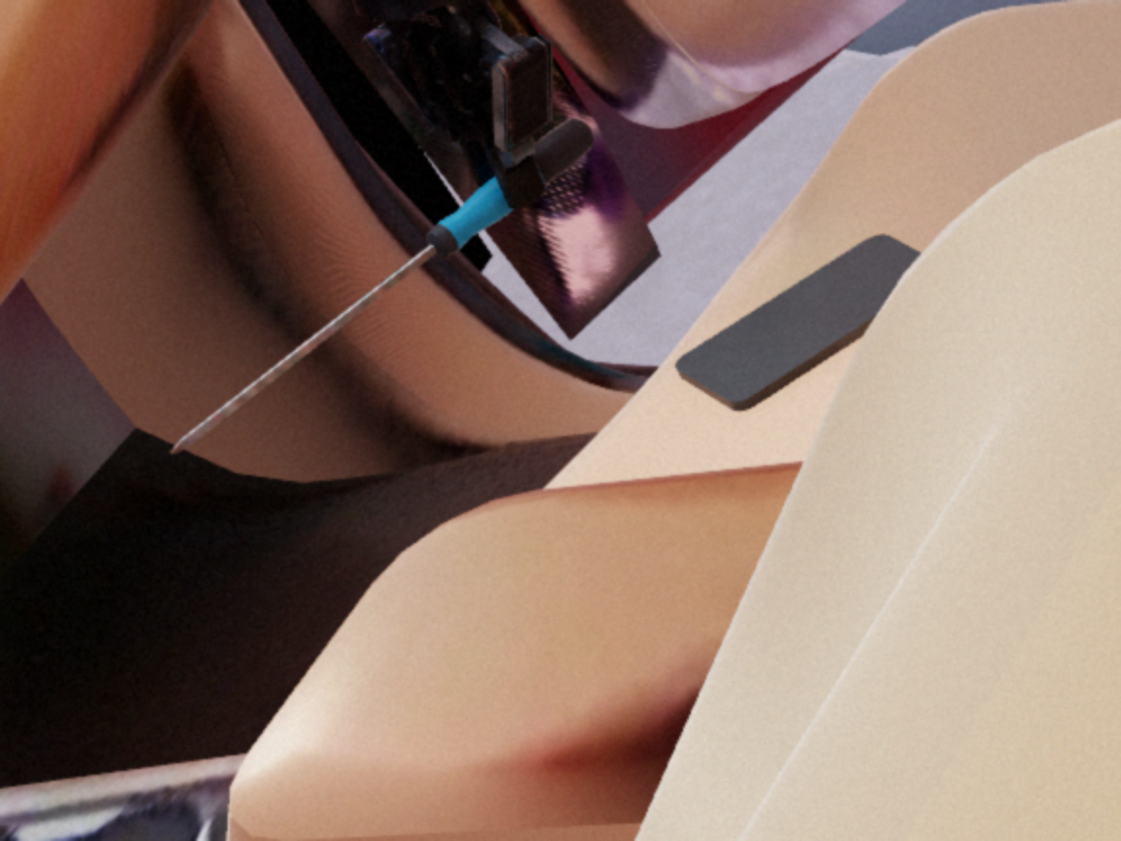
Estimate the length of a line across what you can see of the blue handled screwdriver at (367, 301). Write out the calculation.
Real span ≈ 21.8 cm
Endpoints: (183, 449), (501, 194)
Span in the image = √((501 - 183)² + (449 - 194)²) = 408 px
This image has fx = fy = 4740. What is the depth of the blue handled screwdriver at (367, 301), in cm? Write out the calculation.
Distance from the camera = focal length × real span / span in the image = 4740 × 21.8 / 408 = 253.3 cm
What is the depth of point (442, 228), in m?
2.426
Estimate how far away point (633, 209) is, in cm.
297.3
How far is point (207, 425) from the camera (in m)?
2.371
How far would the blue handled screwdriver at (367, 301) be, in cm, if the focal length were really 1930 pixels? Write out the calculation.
Distance from the camera = focal length × real span / span in the image = 1930 × 21.8 / 408 = 103.1 cm
